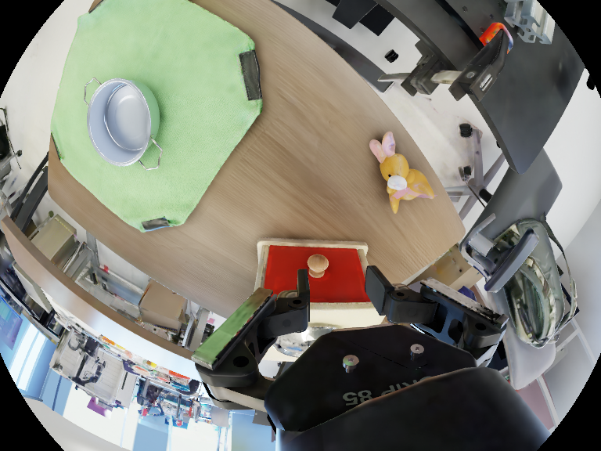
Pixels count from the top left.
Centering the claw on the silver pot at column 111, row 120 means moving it 252 millimeters to the left and 160 millimeters up.
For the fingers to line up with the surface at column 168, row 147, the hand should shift 174 millimeters to the left.
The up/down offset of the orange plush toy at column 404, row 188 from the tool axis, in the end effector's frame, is 68 millimeters up.
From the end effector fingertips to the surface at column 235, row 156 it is 162 millimeters.
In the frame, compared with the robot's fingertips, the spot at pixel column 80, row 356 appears lower.
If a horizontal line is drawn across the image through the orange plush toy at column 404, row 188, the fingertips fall below it.
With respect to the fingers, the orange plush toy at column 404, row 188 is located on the right.
